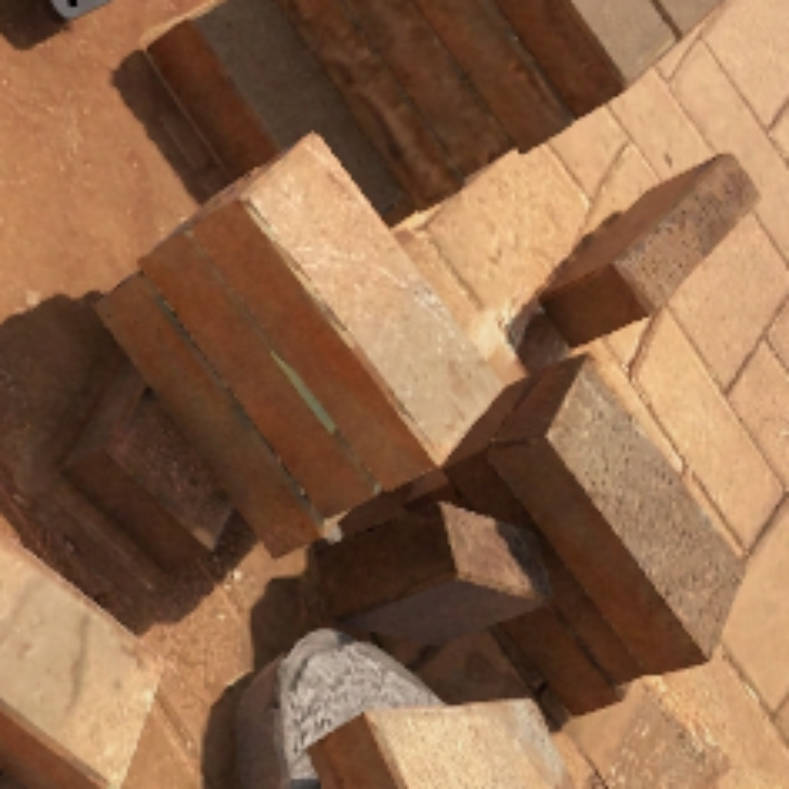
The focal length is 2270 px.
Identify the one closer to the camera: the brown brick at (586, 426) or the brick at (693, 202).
The brown brick.
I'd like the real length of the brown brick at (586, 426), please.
21 cm.
